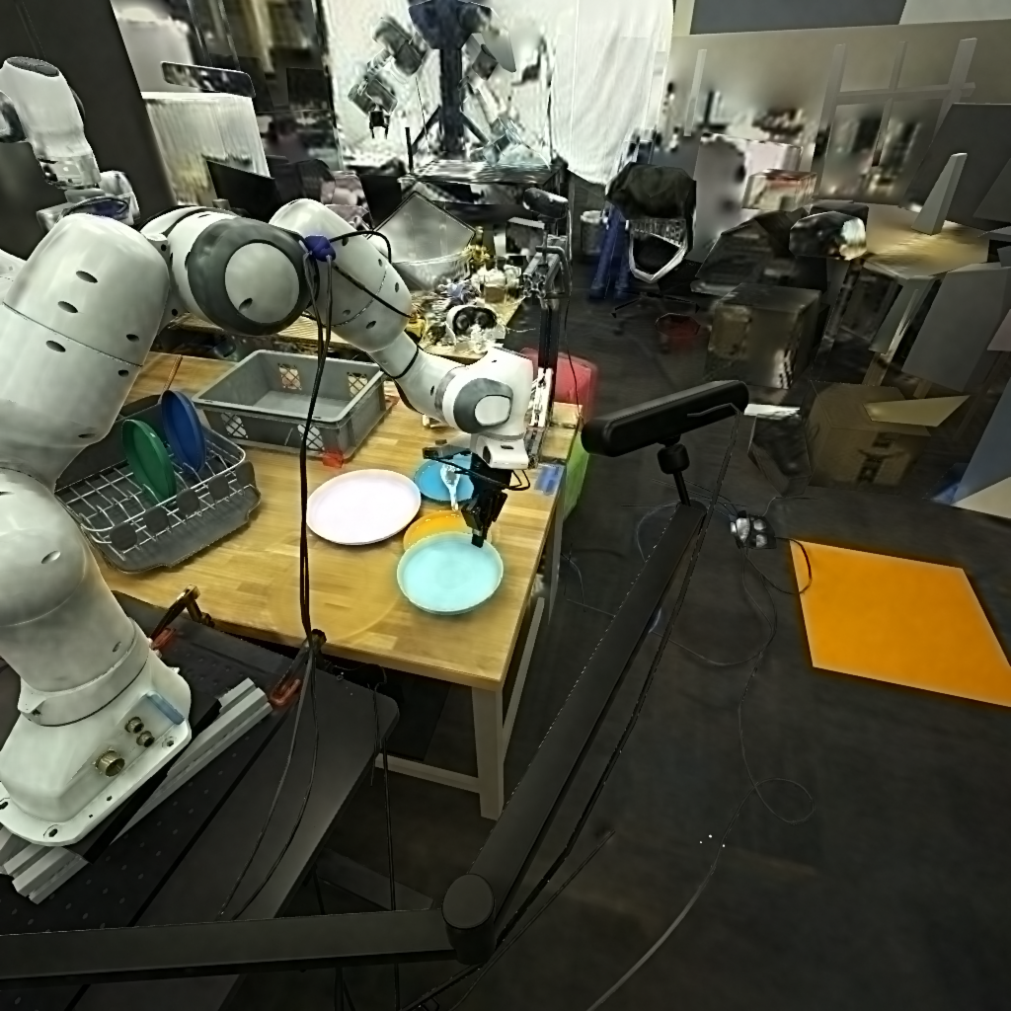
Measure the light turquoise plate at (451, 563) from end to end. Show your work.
Actual size ≈ 18.7 cm
Edge pixels: (396, 573), (503, 573)
Apparent size = 503 − 396 = 107 px
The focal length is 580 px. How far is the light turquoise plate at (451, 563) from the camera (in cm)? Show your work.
Distance = focal length × actual size / apparent size = 580 × 18.7 / 107 = 101.4 cm
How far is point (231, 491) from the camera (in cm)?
125.9
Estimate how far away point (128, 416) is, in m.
1.25
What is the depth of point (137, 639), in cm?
66.9
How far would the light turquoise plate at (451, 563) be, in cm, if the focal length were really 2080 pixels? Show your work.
Distance = focal length × actual size / apparent size = 2080 × 18.7 / 107 = 363.5 cm
